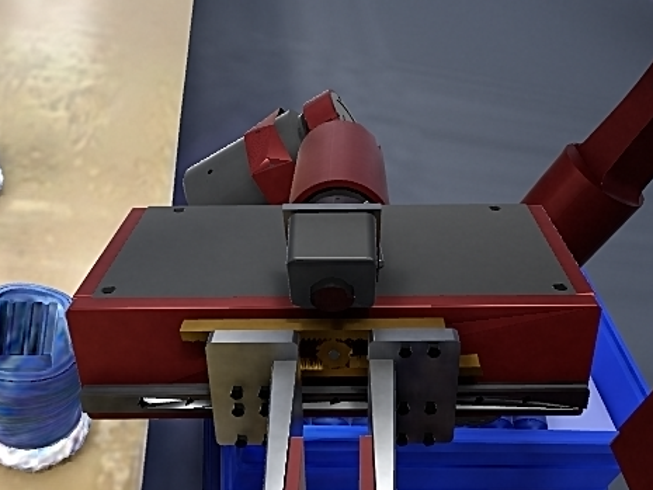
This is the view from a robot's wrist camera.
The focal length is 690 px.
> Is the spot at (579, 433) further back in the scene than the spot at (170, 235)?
yes
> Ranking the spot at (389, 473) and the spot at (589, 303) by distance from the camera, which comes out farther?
the spot at (589, 303)
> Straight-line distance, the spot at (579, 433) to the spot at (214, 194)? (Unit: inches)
approx. 33.1 inches
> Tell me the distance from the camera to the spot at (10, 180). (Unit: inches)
approx. 28.2 inches
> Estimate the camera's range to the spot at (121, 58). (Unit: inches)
approx. 36.9 inches
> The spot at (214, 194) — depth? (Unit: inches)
approx. 15.6 inches
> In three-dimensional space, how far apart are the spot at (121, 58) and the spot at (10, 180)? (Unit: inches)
approx. 11.6 inches
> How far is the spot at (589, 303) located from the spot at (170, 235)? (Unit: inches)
approx. 5.6 inches
